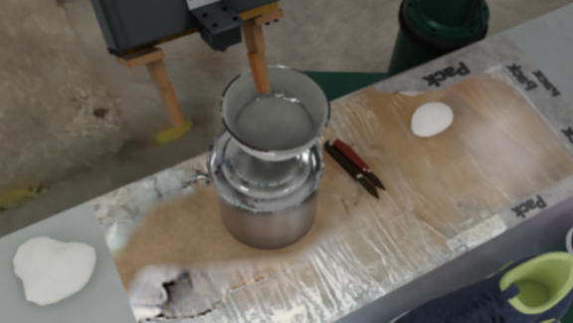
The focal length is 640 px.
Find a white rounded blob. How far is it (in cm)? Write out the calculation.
Location: (51, 275)
Edges: (14, 266), (89, 278)
Size in the image = √((89 − 14)² + (278 − 266)²) = 76 px
Real size ≈ 8.5 cm
Depth = focal length × real size ÷ size in the image = 640 × 8.5 ÷ 76 = 71.6 cm
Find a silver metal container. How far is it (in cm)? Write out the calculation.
Location: (244, 157)
Edges: (210, 146), (325, 167)
Size in the image = √((325 − 210)² + (167 − 146)²) = 117 px
Real size ≈ 12.8 cm
Depth = focal length × real size ÷ size in the image = 640 × 12.8 ÷ 117 = 70.0 cm
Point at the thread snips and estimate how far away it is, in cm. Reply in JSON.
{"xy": [342, 158], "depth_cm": 83.2}
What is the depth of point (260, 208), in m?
0.669
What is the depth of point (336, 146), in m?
0.838
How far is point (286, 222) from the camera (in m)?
0.705
